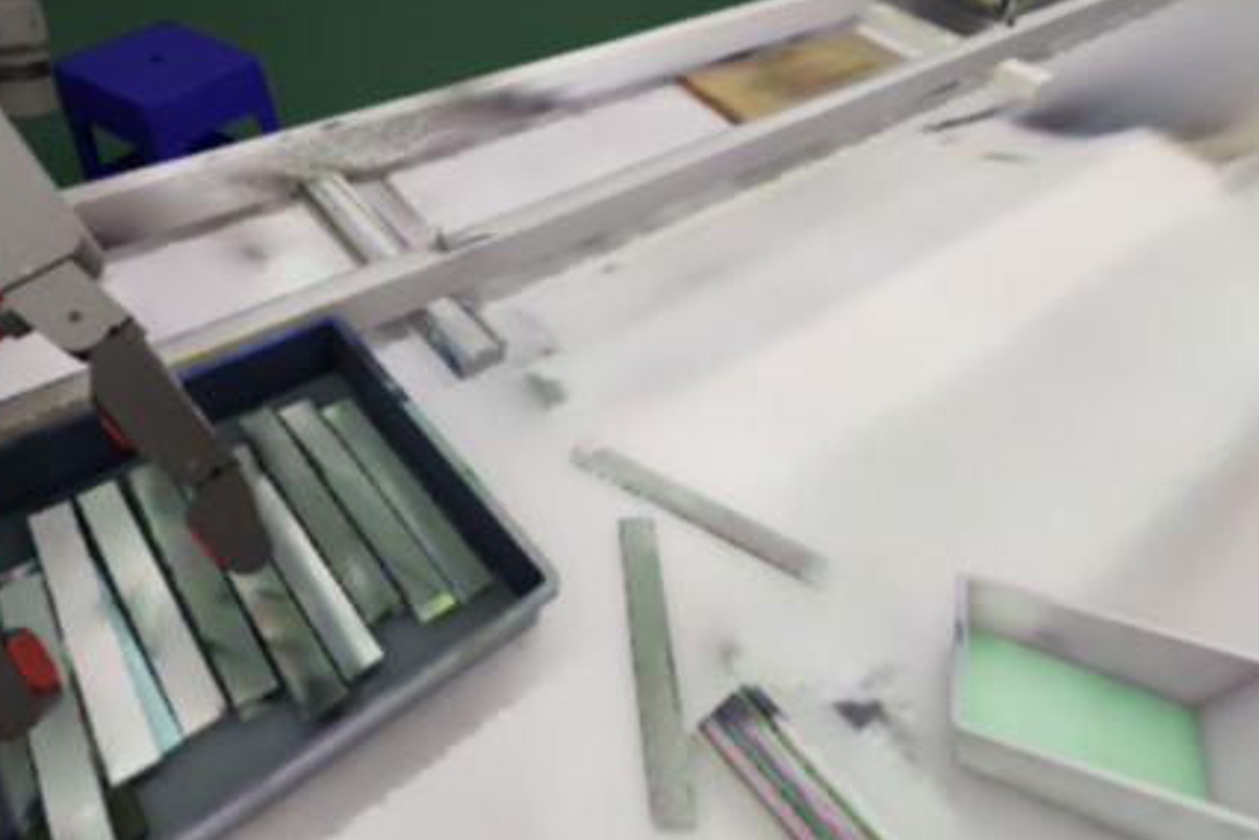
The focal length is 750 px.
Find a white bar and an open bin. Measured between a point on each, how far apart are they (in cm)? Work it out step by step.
White bar: at (86, 632), depth ≈ 43.7 cm
Open bin: at (1118, 741), depth ≈ 44.6 cm
Offset in the image plane ≈ 60.9 cm
Depth offset = 44.6 − 43.7 = 0.9 cm
Distance = √(offset in the image plane² + depth offset²) = √(60.9² + 0.9²) = 60.9 cm
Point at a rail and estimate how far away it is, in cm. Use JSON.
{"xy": [564, 228], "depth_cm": 67.4}
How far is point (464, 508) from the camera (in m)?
0.49
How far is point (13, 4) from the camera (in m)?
0.63
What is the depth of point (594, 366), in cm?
62.8
